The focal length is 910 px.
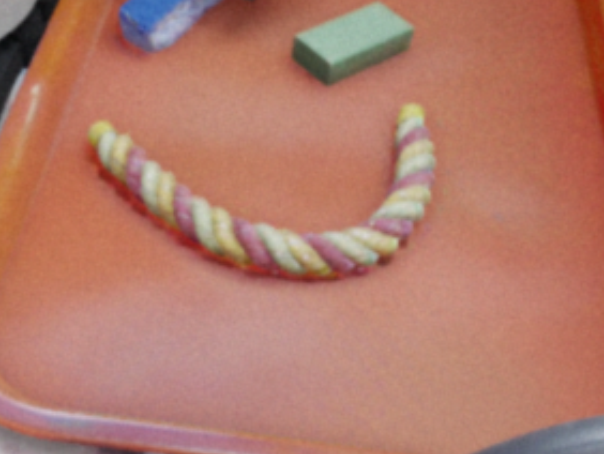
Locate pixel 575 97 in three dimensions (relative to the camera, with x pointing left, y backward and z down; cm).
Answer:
(-14.3, -48.6, -6.8)

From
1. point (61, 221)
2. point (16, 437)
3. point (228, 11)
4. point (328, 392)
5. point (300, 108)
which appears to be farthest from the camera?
point (228, 11)

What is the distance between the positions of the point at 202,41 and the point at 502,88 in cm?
15.9

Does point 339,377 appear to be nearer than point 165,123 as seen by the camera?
Yes

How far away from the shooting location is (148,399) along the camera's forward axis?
32.7 centimetres

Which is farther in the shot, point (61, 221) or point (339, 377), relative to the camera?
point (61, 221)

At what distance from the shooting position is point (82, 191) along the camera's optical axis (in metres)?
0.39

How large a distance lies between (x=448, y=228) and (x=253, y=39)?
0.16m

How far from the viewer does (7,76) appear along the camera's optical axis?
17.23 inches

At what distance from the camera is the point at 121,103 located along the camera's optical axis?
43.7 cm

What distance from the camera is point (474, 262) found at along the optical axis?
0.40m

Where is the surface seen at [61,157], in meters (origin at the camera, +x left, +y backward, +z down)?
(0.108, -0.407, -0.031)

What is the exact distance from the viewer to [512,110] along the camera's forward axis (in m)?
0.47

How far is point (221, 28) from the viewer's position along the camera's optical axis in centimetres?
48.9

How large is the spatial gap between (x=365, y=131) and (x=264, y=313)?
126 mm

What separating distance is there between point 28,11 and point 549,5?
0.29m

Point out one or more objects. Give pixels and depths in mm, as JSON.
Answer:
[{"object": "green block", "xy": [358, 39], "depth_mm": 472}]

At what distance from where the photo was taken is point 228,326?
1.162 ft
